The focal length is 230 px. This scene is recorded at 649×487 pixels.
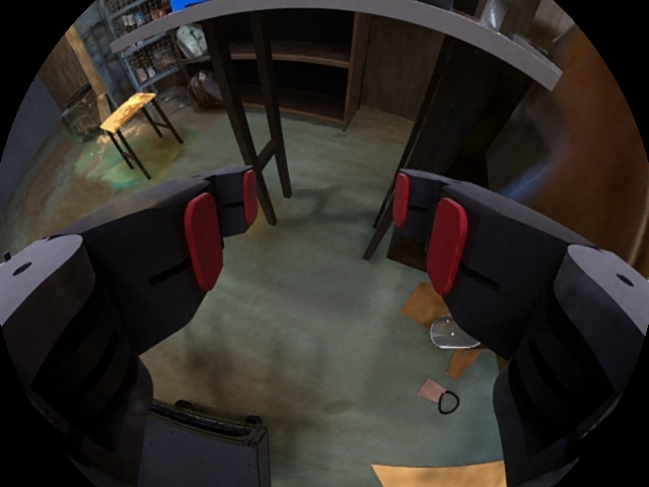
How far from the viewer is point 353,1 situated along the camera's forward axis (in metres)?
0.116

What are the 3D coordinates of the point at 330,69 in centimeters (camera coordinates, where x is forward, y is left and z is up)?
(127.6, -3.9, 120.2)

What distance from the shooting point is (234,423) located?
1.819 feet

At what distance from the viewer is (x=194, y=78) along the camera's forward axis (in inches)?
49.91

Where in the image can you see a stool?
[138, 103]

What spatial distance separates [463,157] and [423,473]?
1.292 m

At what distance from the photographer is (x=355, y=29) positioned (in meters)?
0.752

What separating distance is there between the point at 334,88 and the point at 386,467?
2261 millimetres

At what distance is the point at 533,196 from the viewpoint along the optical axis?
20.8 centimetres

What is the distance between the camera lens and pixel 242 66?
1.406m

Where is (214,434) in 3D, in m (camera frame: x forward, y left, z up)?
(0.439, 0.312, -0.541)

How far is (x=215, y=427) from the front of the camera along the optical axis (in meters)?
0.525

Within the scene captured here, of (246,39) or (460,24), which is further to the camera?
(246,39)

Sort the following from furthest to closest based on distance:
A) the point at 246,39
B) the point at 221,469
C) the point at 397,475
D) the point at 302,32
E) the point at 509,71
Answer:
the point at 246,39 → the point at 302,32 → the point at 397,475 → the point at 221,469 → the point at 509,71

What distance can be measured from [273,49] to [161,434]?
190.9cm

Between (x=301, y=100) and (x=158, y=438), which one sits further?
(x=301, y=100)

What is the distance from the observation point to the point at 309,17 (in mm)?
941

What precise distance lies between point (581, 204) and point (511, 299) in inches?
8.62
